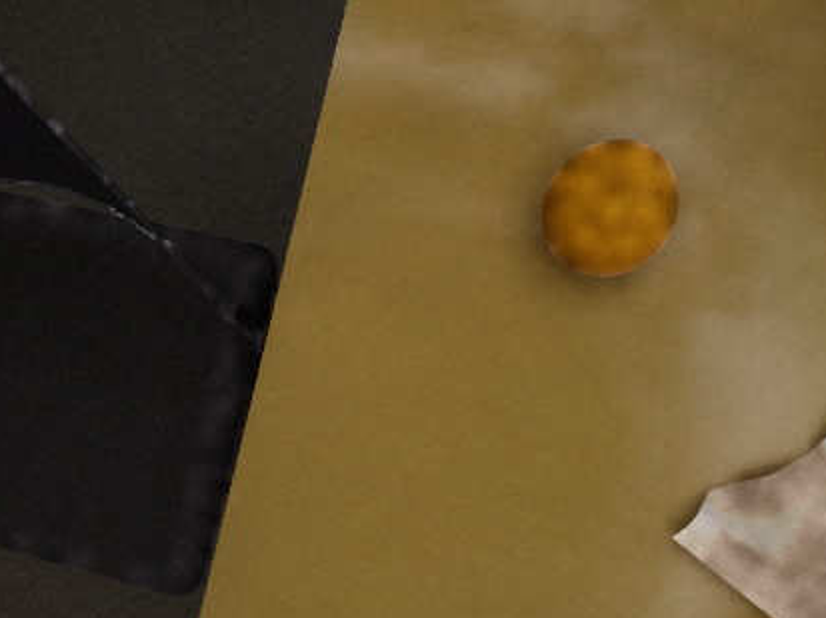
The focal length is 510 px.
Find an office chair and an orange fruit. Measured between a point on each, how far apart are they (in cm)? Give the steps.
Office chair: pixel (95, 347), depth ≈ 63.4 cm
Orange fruit: pixel (595, 191), depth ≈ 25.9 cm
Difference across the image ≈ 51.0 cm
Depth difference = 63.4 - 25.9 = 37.5 cm
Straight-line distance = √(difference across the image² + depth difference²) = √(51.0² + 37.5²) = 63.3 cm
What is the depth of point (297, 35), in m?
1.41
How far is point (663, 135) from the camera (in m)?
0.32
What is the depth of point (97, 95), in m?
1.45
